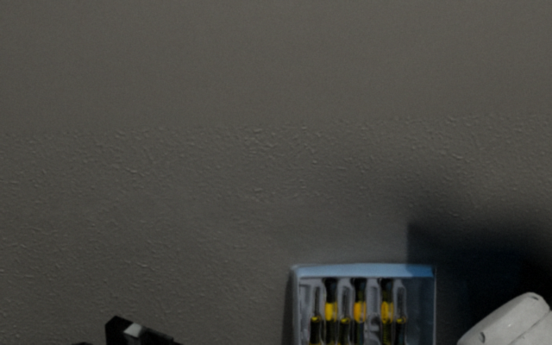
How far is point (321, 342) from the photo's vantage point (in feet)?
7.988

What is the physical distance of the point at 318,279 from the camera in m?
2.388

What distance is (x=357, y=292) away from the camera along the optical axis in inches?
94.17

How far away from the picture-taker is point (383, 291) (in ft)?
7.839

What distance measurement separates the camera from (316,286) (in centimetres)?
239.8

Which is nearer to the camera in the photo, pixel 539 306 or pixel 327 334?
pixel 539 306

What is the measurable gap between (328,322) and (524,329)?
0.671 m

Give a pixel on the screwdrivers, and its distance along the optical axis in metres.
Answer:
(331, 325), 2.416 metres

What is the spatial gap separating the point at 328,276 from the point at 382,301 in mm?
78

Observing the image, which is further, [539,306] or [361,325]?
[361,325]

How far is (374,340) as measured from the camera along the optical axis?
2.438 m

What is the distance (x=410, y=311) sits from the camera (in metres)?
2.405

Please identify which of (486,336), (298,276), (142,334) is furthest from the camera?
(298,276)

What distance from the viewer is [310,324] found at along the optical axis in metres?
2.419

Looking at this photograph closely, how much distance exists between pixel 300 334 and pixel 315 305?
0.050 metres

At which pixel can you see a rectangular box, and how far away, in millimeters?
(414, 304), 2400 millimeters

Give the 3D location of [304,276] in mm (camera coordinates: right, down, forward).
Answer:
(36, 132, 2390)

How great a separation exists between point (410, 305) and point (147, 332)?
1.268 ft

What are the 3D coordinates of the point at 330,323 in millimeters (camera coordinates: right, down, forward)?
(70, 194, 2414)
